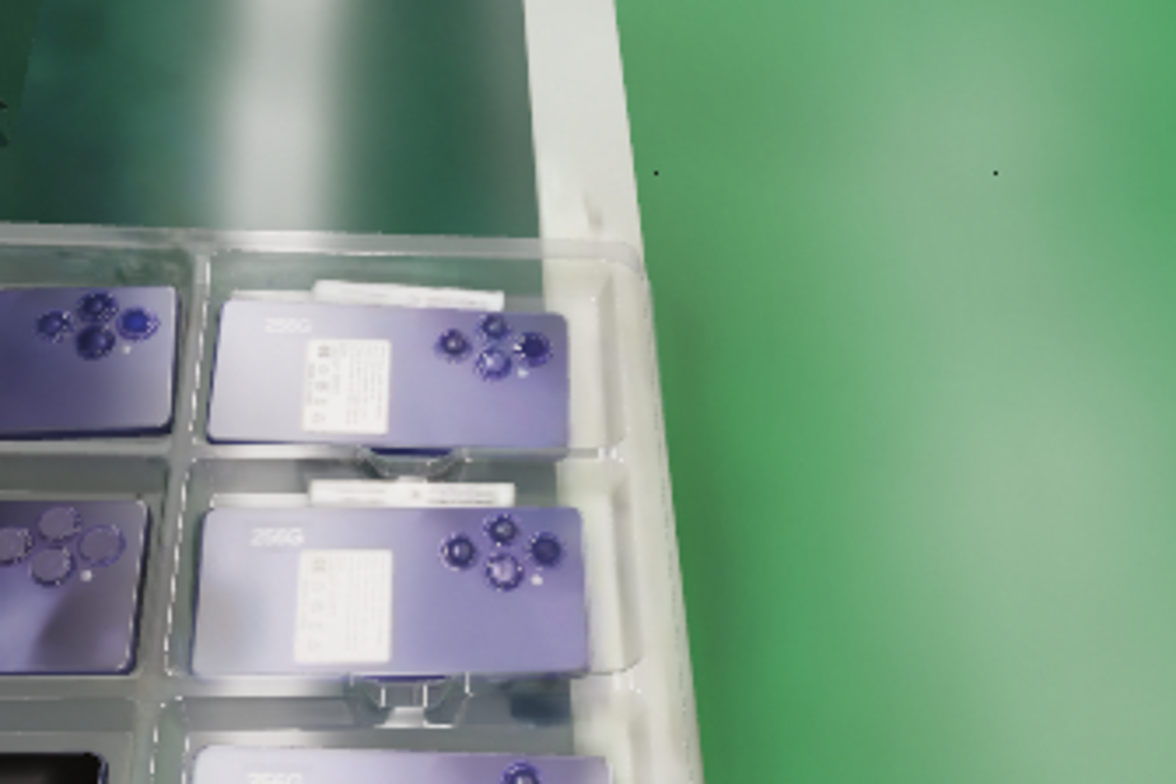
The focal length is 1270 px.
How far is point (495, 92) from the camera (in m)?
0.701
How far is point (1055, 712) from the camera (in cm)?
56.4
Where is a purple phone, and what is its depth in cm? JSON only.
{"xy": [288, 572], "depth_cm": 53.3}
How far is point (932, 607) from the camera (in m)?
0.583
